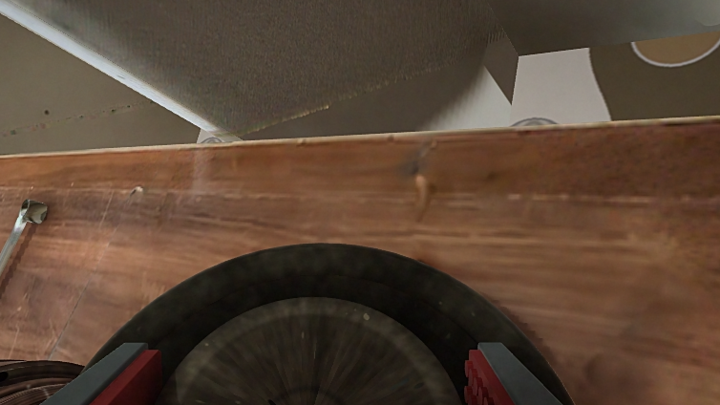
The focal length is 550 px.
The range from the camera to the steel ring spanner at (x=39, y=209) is 0.383 m.
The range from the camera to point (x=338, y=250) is 0.154 m.
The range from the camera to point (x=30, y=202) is 0.379 m.
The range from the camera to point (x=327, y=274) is 0.148 m.
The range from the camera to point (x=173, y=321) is 0.138 m.
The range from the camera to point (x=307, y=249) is 0.154 m.
